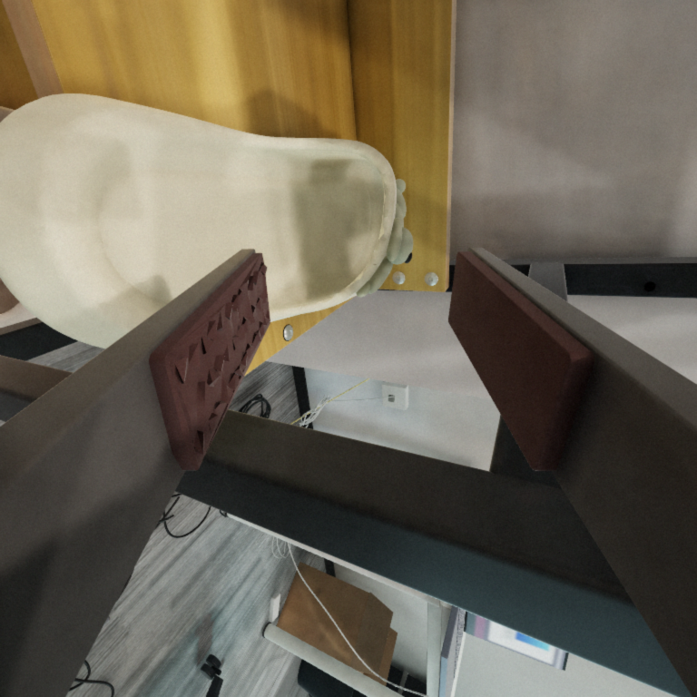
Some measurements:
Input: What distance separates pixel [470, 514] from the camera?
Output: Its depth is about 8.7 cm.
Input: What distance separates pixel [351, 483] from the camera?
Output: Estimated at 10.0 cm.
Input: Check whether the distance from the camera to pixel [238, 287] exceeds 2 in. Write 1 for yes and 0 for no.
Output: 1
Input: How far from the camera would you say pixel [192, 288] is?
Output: It's 6.5 cm away.
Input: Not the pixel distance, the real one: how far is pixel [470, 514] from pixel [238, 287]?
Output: Close to 7.5 cm.
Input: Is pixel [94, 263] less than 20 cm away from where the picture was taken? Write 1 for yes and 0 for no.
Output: 1
